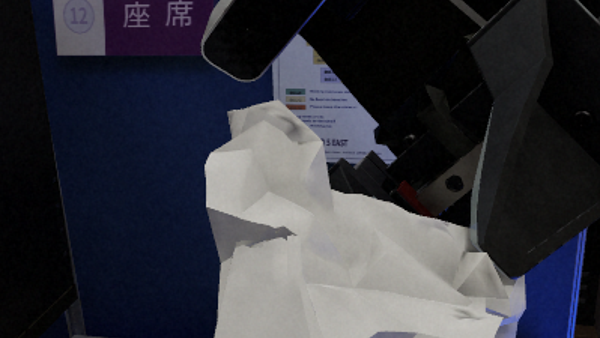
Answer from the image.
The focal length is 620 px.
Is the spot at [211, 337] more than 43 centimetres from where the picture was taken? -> yes
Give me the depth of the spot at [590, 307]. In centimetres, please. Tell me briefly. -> In this image, the depth of the spot at [590, 307] is roughly 182.1 centimetres.
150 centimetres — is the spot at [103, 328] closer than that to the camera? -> yes
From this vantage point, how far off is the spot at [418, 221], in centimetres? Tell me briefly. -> In camera coordinates, the spot at [418, 221] has a depth of 12.3 centimetres.
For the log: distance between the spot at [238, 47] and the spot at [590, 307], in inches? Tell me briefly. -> As the crow flies, the spot at [238, 47] to the spot at [590, 307] is 74.7 inches.
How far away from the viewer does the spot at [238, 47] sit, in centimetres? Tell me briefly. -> The distance from the camera to the spot at [238, 47] is 20.2 centimetres.
